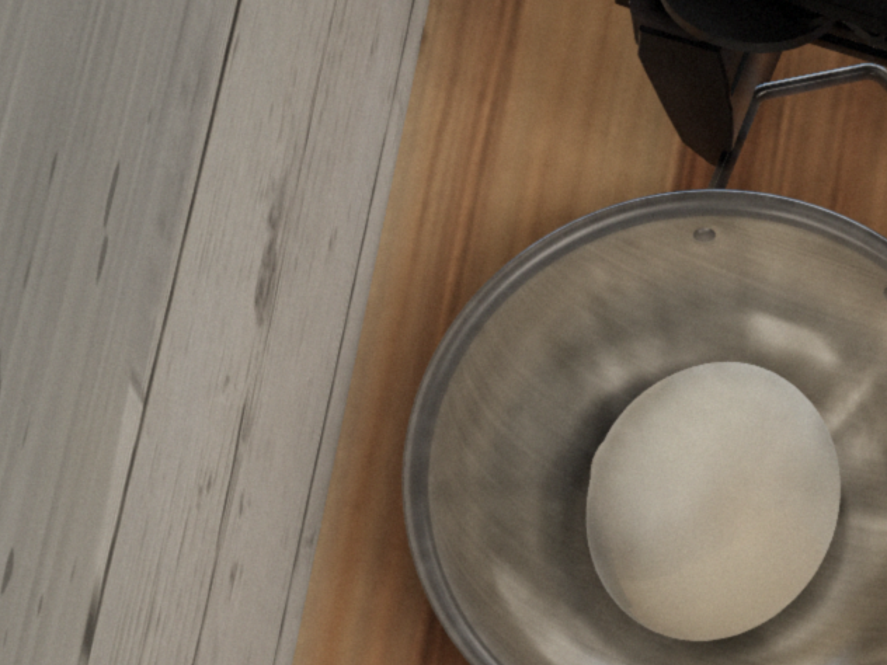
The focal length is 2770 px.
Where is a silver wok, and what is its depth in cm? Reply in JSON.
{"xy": [595, 285], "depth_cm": 46.8}
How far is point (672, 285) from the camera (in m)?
0.472
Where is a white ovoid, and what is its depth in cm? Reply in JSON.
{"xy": [758, 476], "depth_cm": 43.3}
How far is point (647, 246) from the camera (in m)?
0.465
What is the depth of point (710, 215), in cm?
45.8
